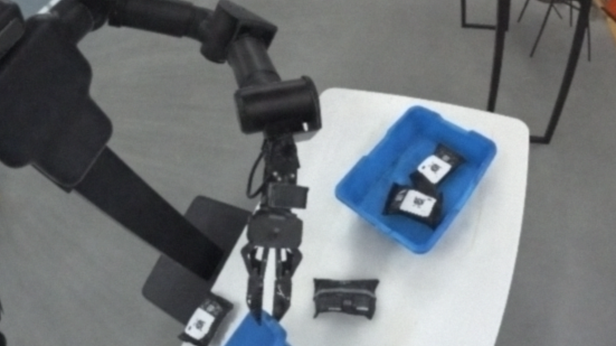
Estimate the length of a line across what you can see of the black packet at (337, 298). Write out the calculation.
True span ≈ 12.6 cm
Endpoints: (313, 298), (376, 299)
Span in the image = √((376 − 313)² + (299 − 298)²) = 63 px
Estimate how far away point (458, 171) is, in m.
0.686
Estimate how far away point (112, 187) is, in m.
0.820
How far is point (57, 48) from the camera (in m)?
0.433
